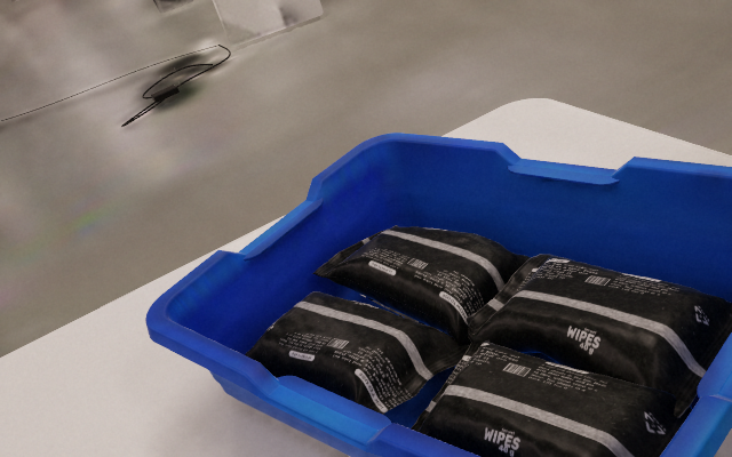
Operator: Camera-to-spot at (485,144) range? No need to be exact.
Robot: Maybe 21 inches.
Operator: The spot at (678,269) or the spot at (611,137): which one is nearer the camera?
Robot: Looks like the spot at (678,269).
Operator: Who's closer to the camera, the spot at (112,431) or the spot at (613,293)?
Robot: The spot at (613,293) is the nearer one.
